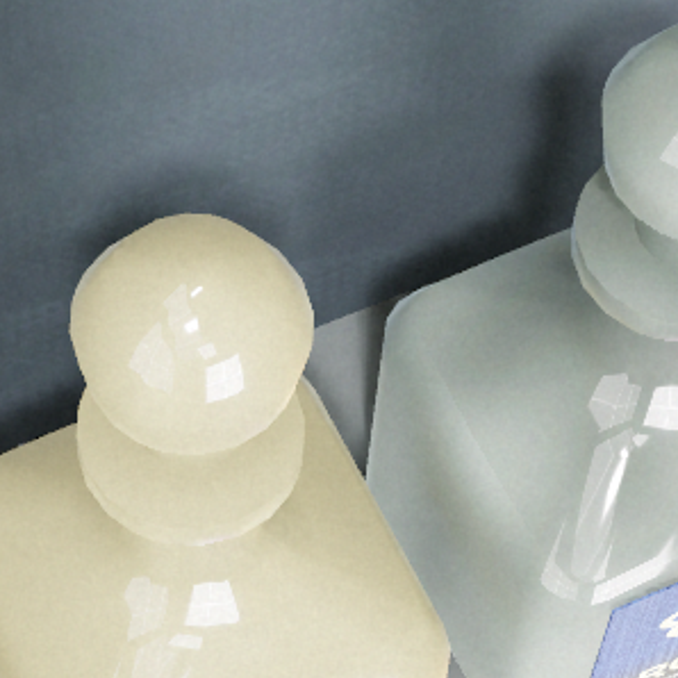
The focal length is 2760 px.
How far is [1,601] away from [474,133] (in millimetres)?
151

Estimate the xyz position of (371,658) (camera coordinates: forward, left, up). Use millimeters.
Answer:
(492, -6, -57)

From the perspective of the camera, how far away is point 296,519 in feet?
1.615

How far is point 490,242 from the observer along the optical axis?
0.622 m

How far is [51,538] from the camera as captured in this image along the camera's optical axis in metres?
0.493

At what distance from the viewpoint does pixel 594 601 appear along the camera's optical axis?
1.663ft

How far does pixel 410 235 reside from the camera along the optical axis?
0.602 metres

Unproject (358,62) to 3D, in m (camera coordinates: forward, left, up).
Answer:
(0.534, -0.004, 0.053)

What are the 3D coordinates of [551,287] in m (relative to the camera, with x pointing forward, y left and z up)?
(0.522, -0.040, 0.010)

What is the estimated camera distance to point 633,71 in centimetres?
44.8

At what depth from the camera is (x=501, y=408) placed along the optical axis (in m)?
0.516

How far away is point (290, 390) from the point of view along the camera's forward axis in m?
0.426

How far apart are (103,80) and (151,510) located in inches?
3.59

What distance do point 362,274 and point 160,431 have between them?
0.625ft

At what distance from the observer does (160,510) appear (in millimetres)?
449
